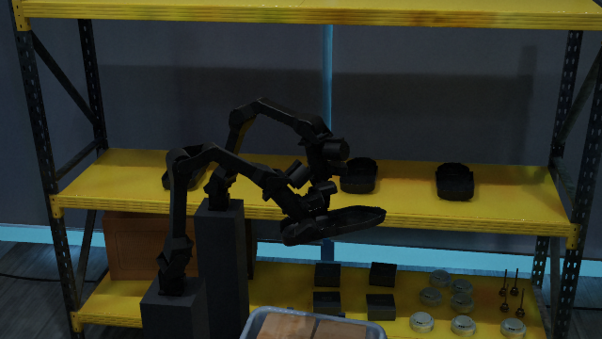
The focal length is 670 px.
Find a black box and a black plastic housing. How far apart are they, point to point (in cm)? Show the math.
Black box: pixel (381, 277), depth ≈ 287.0 cm
Black plastic housing: pixel (342, 221), depth ≈ 201.4 cm
Offset across the image ≈ 37.7 cm
Depth offset = 287.0 - 201.4 = 85.6 cm
Total distance = √(offset across the image² + depth offset²) = √(37.7² + 85.6²) = 93.5 cm
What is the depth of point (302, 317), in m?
2.17
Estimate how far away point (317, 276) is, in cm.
287.0
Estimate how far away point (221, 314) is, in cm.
236.7
